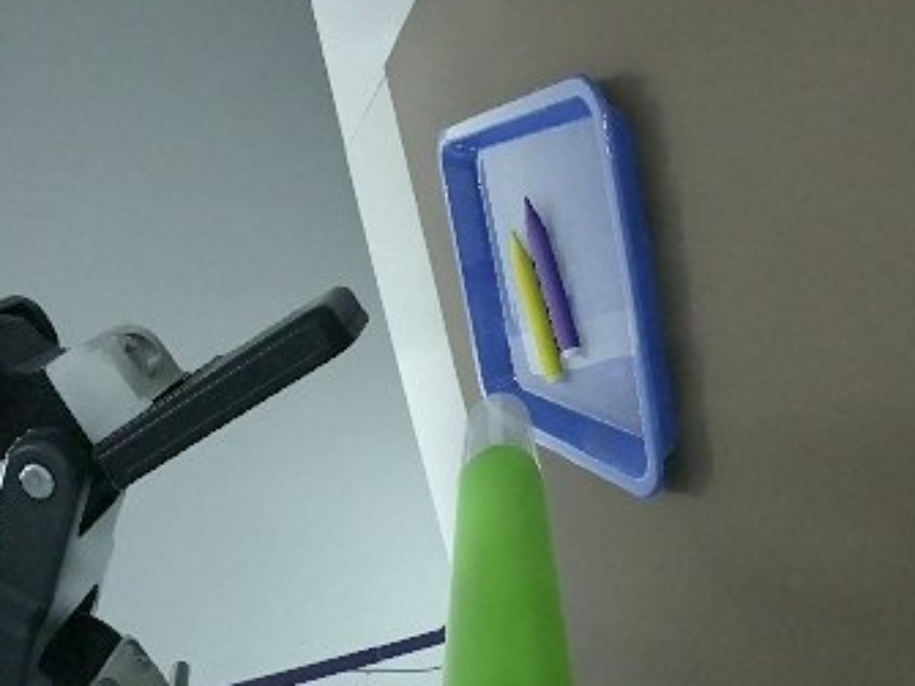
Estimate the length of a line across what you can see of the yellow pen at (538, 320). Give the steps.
Physical span ≈ 12.7 cm
Endpoints: (512, 230), (556, 382)
Apparent span = √((556 − 512)² + (382 − 230)²) = 158 px
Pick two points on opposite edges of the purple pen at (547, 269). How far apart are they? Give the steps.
Physical span ≈ 12.6 cm
Endpoints: (526, 197), (573, 357)
Apparent span = √((573 − 526)² + (357 − 197)²) = 167 px
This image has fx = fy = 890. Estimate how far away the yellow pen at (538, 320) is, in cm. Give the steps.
Depth = focal length × physical span ÷ apparent span = 890 × 12.7 ÷ 158 = 71.5 cm
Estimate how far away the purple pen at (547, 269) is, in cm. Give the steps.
Depth = focal length × physical span ÷ apparent span = 890 × 12.6 ÷ 167 = 67.1 cm
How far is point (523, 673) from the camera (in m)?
0.089
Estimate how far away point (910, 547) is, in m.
0.363
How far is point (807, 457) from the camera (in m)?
0.425
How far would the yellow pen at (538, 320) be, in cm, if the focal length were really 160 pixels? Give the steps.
Depth = focal length × physical span ÷ apparent span = 160 × 12.7 ÷ 158 = 12.9 cm
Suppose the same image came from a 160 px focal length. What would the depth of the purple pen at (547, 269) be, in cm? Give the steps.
Depth = focal length × physical span ÷ apparent span = 160 × 12.6 ÷ 167 = 12.1 cm
